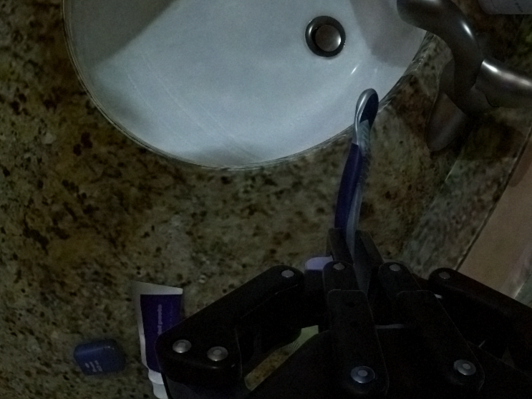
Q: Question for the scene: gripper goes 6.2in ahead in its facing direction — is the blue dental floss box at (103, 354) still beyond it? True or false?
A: False
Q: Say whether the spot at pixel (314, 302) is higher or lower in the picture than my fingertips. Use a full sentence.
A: In the picture, the spot at pixel (314, 302) appears lower than the fingertips.
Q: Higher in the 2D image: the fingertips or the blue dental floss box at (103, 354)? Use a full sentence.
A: In the 2D image, the fingertips appear higher than the blue dental floss box at (103, 354).
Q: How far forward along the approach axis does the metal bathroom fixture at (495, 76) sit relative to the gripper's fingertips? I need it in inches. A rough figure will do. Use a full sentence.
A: Counting only the direction the gripper points, the metal bathroom fixture at (495, 76) is ahead of the jaw tips by 5in.
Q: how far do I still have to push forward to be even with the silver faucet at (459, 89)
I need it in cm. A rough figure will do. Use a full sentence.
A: Depth-wise, along the approach, the silver faucet at (459, 89) lies in front of the fingers by 16cm.
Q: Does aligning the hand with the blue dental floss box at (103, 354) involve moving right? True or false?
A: False
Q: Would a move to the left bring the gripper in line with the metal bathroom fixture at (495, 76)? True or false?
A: False
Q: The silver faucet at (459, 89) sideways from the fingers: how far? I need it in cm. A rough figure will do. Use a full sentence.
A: The sideways correction needed to align the end effector with the silver faucet at (459, 89) is 14cm right.
